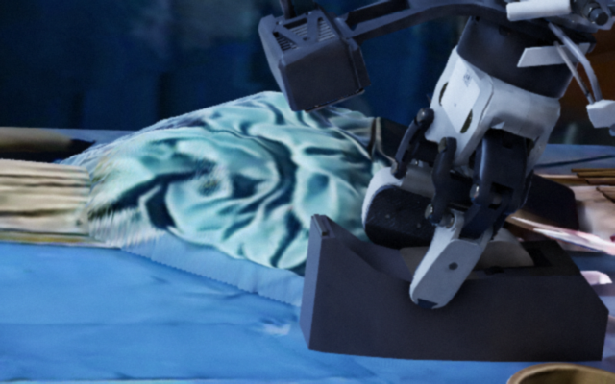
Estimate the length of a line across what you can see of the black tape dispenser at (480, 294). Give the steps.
Physical size ≈ 15.6 cm
Edges: (303, 282), (604, 304)
Apparent size = sqrt((604 - 303)^2 + (304 - 282)^2) = 302 px
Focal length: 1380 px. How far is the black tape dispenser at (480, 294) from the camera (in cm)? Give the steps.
Depth = focal length * physical size / apparent size = 1380 * 15.6 / 302 = 71.3 cm
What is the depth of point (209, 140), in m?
0.903
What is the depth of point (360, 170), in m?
0.910
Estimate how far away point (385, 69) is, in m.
1.491
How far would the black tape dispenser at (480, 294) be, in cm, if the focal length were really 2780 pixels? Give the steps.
Depth = focal length * physical size / apparent size = 2780 * 15.6 / 302 = 143.6 cm
